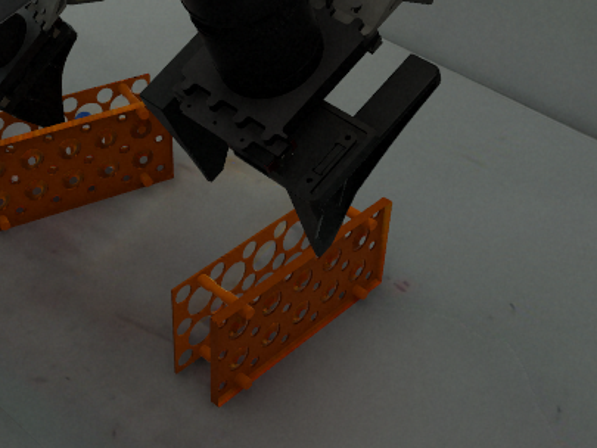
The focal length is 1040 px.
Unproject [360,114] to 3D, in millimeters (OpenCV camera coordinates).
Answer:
(32, -57, 539)

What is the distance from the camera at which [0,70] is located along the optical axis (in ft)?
3.105

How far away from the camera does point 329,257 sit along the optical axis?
90.4 cm

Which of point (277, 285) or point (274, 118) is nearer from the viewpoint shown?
point (274, 118)

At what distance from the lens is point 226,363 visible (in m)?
0.855

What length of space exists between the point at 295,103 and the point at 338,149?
31 millimetres

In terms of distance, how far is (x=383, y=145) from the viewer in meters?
0.555

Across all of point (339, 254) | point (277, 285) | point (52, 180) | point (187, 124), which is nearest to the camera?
point (187, 124)

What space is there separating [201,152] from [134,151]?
458 mm

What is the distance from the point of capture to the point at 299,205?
53.3cm

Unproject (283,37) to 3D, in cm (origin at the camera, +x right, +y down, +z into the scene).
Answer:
(-0.7, -8.9, 49.7)

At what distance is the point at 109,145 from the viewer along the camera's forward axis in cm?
104.0

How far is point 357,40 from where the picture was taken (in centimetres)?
53.3

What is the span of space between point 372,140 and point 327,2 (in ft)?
0.235

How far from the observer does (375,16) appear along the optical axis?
1.768 ft

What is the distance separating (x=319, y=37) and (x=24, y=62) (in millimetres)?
491

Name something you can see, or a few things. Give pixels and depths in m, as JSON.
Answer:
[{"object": "orange rack", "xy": [115, 133], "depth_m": 1.036}]

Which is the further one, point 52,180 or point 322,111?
point 52,180
